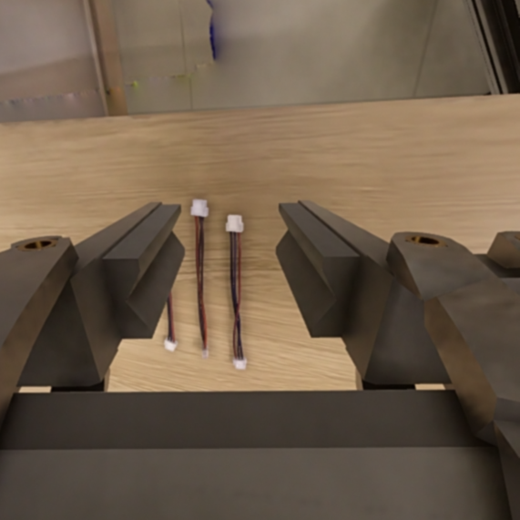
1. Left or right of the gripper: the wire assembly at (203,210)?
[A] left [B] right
A
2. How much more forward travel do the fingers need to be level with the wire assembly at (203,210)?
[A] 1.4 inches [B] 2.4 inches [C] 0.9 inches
B
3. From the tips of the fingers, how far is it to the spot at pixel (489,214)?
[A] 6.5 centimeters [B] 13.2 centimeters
B
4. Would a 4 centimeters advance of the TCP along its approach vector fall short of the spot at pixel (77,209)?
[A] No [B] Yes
B
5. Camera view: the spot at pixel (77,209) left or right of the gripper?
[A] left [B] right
A
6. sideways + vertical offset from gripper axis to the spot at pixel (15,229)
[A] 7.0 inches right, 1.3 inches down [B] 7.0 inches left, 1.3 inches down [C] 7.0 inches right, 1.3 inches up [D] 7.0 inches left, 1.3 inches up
B
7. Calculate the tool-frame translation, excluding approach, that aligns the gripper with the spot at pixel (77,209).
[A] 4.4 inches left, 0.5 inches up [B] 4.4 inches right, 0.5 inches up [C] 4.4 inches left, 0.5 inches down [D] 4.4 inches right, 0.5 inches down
C
